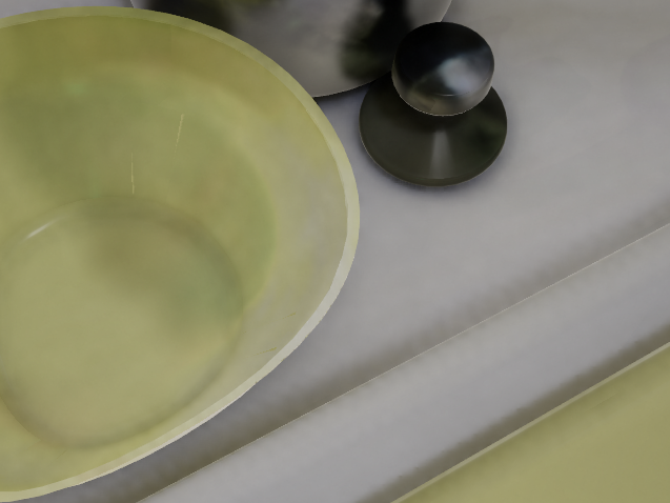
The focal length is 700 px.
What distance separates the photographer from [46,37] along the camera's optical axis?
29.2 cm

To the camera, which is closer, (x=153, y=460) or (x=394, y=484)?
(x=394, y=484)

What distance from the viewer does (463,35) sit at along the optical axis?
327 millimetres

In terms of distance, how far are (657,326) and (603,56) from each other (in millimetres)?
272

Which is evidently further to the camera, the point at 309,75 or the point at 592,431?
the point at 309,75

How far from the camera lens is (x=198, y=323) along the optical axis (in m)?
0.31

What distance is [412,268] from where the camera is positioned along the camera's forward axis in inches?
13.09

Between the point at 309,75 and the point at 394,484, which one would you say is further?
the point at 309,75

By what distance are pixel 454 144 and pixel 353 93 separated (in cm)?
6.4

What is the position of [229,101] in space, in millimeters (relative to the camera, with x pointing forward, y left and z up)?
(303, 45, 64)

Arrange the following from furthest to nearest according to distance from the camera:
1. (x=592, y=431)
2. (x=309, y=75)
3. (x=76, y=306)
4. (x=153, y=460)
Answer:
(x=309, y=75) > (x=76, y=306) > (x=153, y=460) > (x=592, y=431)

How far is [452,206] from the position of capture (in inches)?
13.70

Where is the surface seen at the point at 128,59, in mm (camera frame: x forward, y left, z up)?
(303, 89, 82)

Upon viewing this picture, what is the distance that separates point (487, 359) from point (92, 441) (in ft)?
0.64

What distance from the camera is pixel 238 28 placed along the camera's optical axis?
1.050 feet

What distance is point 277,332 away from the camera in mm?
279

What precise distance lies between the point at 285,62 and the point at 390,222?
0.293 feet

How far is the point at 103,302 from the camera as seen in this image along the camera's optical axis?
31.2 cm

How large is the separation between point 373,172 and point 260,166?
0.07 m

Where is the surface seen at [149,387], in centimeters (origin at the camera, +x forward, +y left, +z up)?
(29.6, 8.0, -5.9)

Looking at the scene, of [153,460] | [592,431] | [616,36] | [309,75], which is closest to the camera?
[592,431]

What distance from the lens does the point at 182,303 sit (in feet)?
1.03
